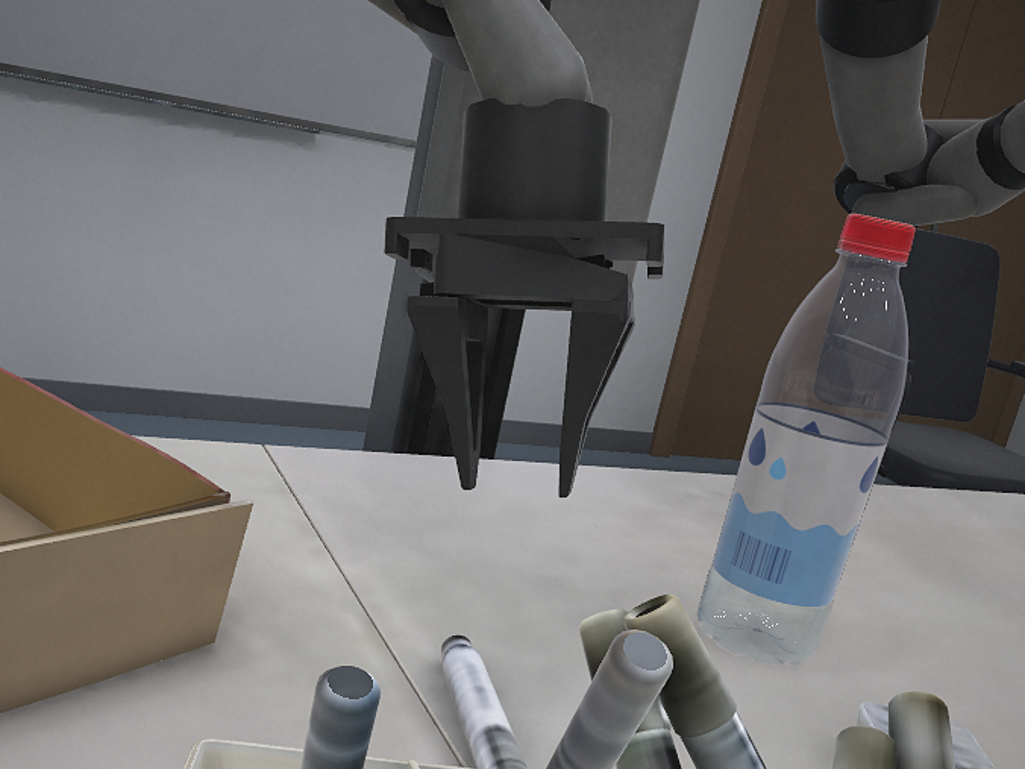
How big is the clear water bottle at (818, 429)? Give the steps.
True size ~ 20.4 cm
Edge pixels: (744, 655), (876, 257)
Size in the image = sqrt((876 - 744)**2 + (655 - 257)**2) = 419 px
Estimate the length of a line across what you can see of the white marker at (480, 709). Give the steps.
True size ~ 1.7 cm
Edge pixels: (459, 718), (500, 701)
Size in the image = sqrt((500 - 459)**2 + (718 - 701)**2) = 44 px
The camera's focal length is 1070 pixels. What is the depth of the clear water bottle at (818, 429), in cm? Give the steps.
Depth = focal length * true size / size in the image = 1070 * 20.4 / 419 = 52.1 cm
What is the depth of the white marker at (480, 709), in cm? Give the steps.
Depth = focal length * true size / size in the image = 1070 * 1.7 / 44 = 41.3 cm
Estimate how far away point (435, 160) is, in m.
0.814
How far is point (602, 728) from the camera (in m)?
0.227
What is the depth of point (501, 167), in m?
0.390
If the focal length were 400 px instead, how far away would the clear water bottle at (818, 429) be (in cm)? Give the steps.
Depth = focal length * true size / size in the image = 400 * 20.4 / 419 = 19.5 cm
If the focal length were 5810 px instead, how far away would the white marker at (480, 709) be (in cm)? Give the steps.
Depth = focal length * true size / size in the image = 5810 * 1.7 / 44 = 224.5 cm
